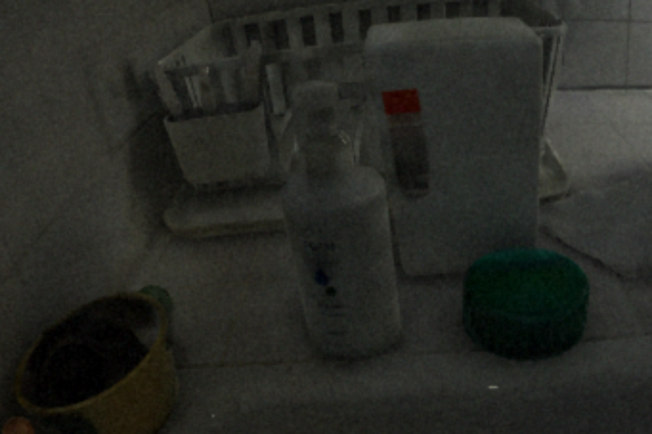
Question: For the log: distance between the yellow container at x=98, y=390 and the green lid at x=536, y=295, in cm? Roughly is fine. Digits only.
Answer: 32

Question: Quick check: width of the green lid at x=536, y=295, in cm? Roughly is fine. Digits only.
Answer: 9

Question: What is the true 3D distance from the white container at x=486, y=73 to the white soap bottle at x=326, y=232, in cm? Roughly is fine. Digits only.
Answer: 17

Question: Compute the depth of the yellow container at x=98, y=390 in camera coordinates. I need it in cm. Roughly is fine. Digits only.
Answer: 37

